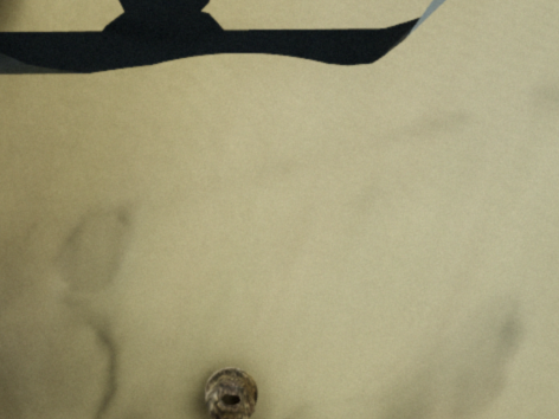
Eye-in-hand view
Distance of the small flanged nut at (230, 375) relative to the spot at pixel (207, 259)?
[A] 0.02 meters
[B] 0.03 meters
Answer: [B] 0.03 meters
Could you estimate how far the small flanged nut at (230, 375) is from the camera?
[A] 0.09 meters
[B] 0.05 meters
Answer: [A] 0.09 meters
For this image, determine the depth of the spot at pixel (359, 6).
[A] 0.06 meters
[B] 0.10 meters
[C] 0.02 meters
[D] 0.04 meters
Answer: [B] 0.10 meters
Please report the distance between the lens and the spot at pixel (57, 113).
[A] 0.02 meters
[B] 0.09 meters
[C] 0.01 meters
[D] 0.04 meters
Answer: [B] 0.09 meters
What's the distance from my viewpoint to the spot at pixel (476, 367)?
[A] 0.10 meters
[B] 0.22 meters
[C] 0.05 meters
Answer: [A] 0.10 meters
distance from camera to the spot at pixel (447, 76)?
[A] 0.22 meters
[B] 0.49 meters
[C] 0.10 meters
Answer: [C] 0.10 meters
